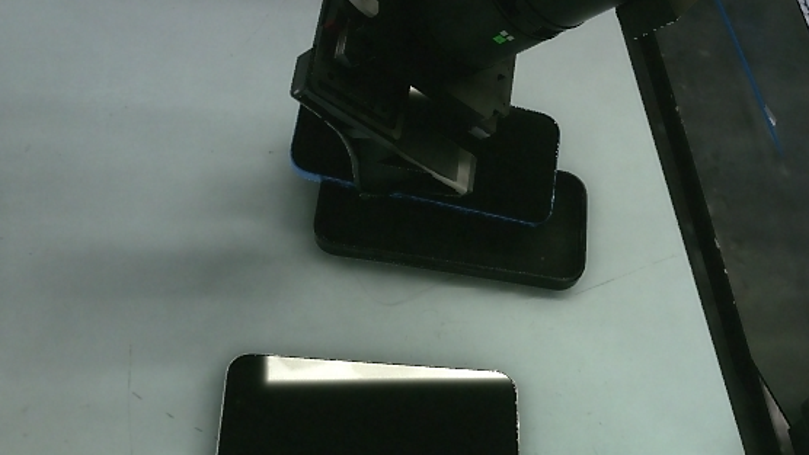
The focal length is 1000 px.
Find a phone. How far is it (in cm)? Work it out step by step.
Location: (349, 444)
Opposite edges: (220, 423), (519, 437)
Apparent size = √((519 − 220)² + (437 − 423)²) = 299 px
True size ≈ 14.6 cm
Distance from the camera = focal length × true size / apparent size = 1000 × 14.6 / 299 = 48.8 cm
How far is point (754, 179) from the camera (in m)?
0.625
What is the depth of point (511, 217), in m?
0.549
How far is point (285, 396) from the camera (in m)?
0.490
